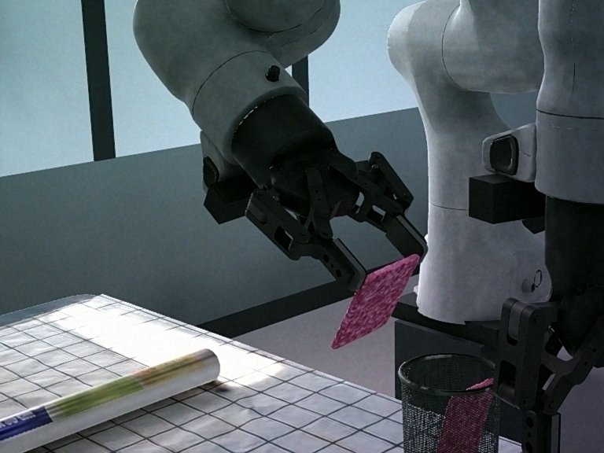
Question: What is the depth separation between the black mesh pen holder at (473,392) and the spot at pixel (208,389), the farther of the two? (in cm) A rough figure will do.
Answer: 28 centimeters

Question: Estimate how far from the lens the spot at pixel (442,180) is. (in cm) A rough figure will do.
Answer: 122 centimeters

Question: What is the distance between the camera and the spot at pixel (230,391)? (in cm) A rough figure will do.
Answer: 109 centimeters

